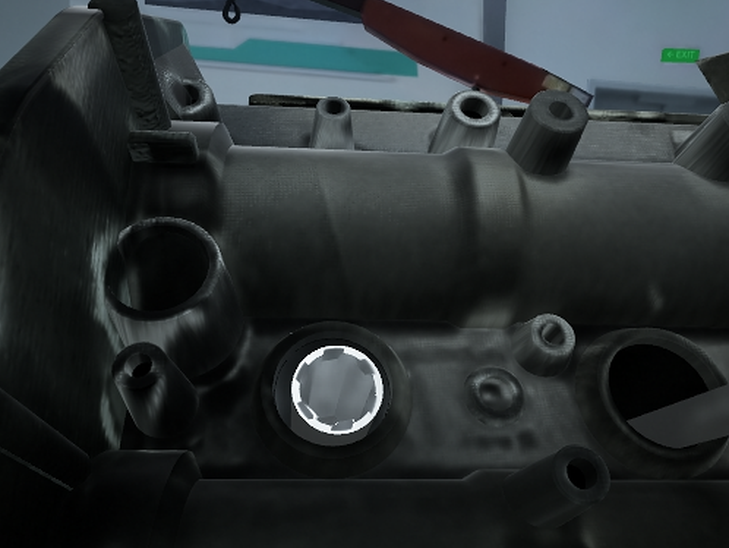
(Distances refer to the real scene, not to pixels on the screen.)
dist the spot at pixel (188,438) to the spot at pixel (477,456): 6.9 centimeters
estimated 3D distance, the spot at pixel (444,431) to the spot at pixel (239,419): 5.0 centimeters
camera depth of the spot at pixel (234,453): 14.1 centimeters
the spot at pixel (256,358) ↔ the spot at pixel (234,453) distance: 2.4 centimeters
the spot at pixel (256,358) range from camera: 15.3 centimeters
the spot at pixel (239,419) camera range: 14.5 centimeters
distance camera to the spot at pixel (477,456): 14.4 centimeters
